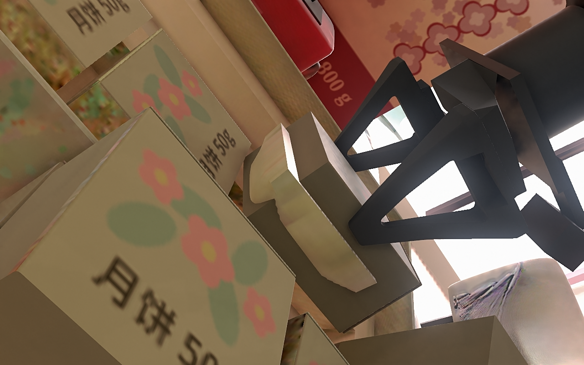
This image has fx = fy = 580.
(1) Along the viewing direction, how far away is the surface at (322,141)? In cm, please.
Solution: 30.4
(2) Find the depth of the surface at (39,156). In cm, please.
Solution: 23.5
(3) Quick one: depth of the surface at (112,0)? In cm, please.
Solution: 30.5
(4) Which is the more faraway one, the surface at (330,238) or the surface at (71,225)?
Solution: surface at (330,238)
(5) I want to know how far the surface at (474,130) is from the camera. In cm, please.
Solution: 25.0
